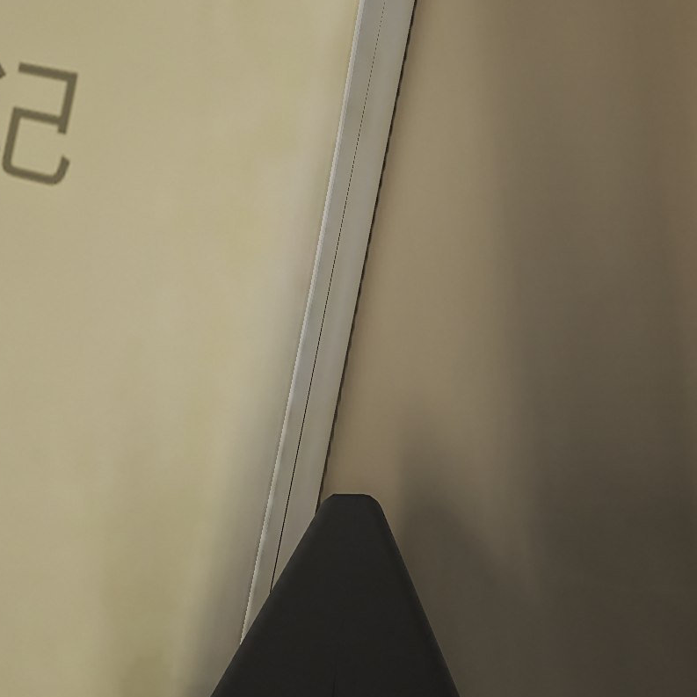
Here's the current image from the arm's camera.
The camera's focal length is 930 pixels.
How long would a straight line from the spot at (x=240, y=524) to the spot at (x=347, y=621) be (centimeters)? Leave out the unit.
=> 5.4
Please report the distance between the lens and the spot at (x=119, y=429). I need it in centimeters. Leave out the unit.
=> 12.1
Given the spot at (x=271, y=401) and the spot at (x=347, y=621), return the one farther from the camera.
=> spot at (x=271, y=401)
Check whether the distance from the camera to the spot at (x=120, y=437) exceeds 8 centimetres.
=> yes
